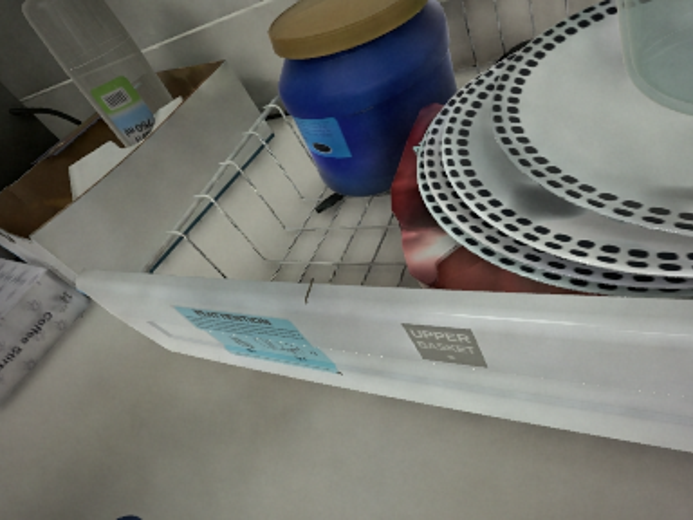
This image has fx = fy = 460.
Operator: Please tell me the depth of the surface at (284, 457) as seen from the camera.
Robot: It's about 32.3 cm away.
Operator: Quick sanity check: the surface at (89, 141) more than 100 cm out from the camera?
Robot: No
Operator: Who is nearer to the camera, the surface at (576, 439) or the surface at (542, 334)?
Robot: It looks like the surface at (542, 334) is nearer.
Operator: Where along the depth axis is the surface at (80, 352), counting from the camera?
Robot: 52.2 cm, roughly.
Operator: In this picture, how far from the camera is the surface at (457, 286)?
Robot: 26.5 cm, roughly.
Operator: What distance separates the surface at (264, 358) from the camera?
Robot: Around 30.5 cm.
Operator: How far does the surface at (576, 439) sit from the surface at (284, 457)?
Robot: Around 19.0 cm.
